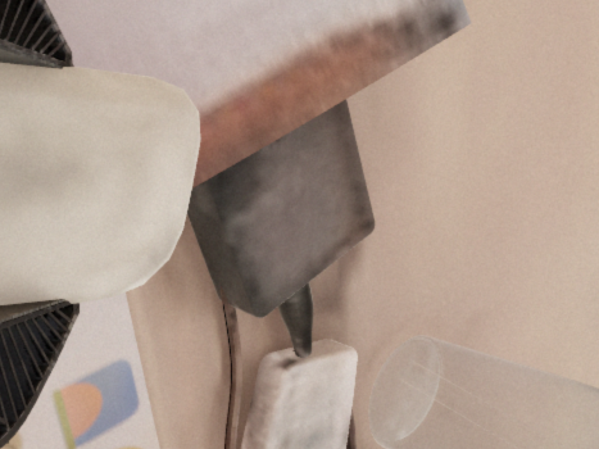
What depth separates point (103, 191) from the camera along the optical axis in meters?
0.18

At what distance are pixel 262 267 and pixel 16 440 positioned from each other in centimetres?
11.3

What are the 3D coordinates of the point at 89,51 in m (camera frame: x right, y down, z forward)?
(-0.066, -0.054, 0.260)

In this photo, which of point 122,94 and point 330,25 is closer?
point 122,94

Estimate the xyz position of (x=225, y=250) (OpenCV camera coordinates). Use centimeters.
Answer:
(-3.0, 1.1, 32.4)

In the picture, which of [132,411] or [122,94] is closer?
[122,94]

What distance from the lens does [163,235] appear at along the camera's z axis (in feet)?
0.64

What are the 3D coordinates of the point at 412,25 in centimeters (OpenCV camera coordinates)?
(4.5, -7.9, 32.0)

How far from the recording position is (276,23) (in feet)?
0.95

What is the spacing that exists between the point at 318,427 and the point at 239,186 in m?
0.14

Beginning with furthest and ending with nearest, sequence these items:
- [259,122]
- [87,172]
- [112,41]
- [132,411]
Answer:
[132,411]
[259,122]
[112,41]
[87,172]

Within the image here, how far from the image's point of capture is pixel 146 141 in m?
0.19

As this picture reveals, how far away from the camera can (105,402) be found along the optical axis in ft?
1.06

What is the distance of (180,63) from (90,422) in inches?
5.75

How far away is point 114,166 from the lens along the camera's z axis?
0.19m

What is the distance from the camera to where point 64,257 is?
0.18 meters

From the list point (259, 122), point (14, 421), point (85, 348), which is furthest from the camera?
point (85, 348)

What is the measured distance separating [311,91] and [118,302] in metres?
0.11

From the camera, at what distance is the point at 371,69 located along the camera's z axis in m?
0.31

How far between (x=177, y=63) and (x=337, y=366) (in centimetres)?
17.9

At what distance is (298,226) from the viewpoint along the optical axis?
0.34m

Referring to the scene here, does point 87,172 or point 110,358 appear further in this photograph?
point 110,358

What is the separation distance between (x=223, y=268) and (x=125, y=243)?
0.477 feet
